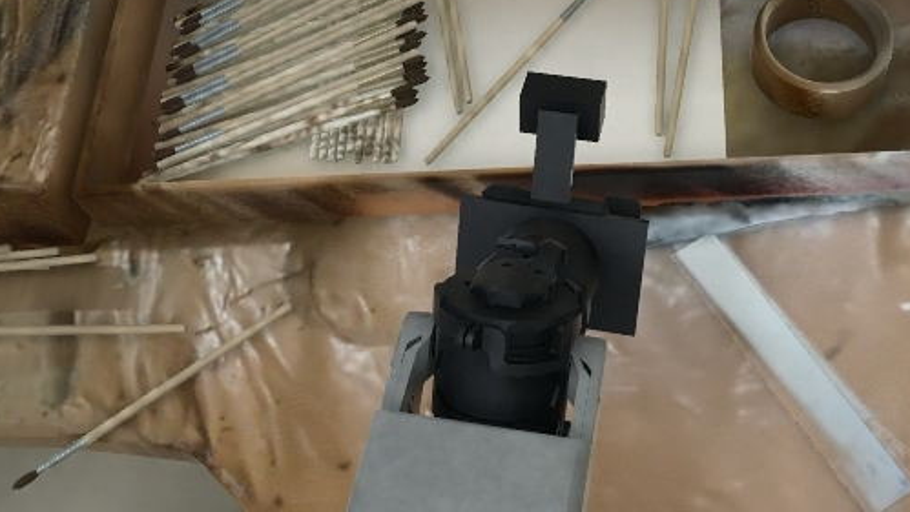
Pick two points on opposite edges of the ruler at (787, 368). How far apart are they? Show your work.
Real size ≈ 20.3 cm
Edges: (691, 244), (893, 504)
Size in pixels = √((893 - 691)² + (504 - 244)²) = 329 px
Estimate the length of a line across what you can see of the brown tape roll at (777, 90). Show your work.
Real size ≈ 9.3 cm
Edges: (753, 36), (889, 63)
Size in pixels = √((889 - 753)² + (63 - 36)²) = 139 px
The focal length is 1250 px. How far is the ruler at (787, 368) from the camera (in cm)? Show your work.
Depth = focal length × real size / size in pixels = 1250 × 20.3 / 329 = 77.1 cm
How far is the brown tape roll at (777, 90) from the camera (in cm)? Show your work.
Depth = focal length × real size / size in pixels = 1250 × 9.3 / 139 = 83.6 cm
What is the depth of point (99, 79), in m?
0.89
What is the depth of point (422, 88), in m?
0.91
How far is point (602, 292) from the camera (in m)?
0.67
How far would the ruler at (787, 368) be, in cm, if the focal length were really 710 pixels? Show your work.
Depth = focal length × real size / size in pixels = 710 × 20.3 / 329 = 43.8 cm
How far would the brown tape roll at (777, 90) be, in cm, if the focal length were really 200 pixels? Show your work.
Depth = focal length × real size / size in pixels = 200 × 9.3 / 139 = 13.4 cm
